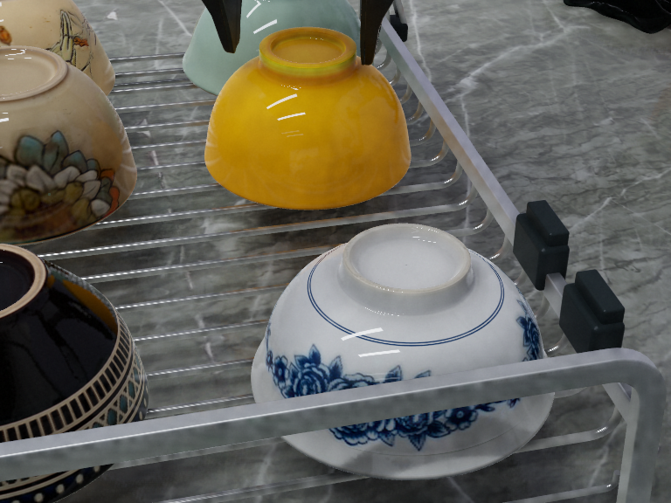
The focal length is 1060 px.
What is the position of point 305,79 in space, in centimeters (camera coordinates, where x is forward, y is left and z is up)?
(52.0, 1.5, 8.5)

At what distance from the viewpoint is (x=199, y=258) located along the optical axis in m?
0.571

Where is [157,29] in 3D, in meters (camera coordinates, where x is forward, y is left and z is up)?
(0.825, 0.139, 0.173)

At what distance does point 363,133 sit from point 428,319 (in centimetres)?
16.9

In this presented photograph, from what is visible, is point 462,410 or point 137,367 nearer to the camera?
point 462,410

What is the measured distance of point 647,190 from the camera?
0.638 m

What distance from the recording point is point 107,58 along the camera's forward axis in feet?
2.082

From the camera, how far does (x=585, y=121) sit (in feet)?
2.333

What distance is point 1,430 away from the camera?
349 mm

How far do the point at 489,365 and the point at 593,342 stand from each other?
48 millimetres

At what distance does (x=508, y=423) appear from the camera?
383 millimetres

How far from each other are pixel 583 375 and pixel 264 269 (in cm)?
24.4

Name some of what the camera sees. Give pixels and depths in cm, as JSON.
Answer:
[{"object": "silver dish rack", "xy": [143, 444], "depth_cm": 32.5}, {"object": "yellow bowl", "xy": [349, 139], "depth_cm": 52.0}]

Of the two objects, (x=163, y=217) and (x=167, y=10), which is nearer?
(x=163, y=217)

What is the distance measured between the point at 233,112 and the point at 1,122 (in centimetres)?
11.2

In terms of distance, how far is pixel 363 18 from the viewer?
1.661 ft

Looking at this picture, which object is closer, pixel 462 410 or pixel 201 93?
pixel 462 410

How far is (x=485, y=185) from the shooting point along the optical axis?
0.505 metres
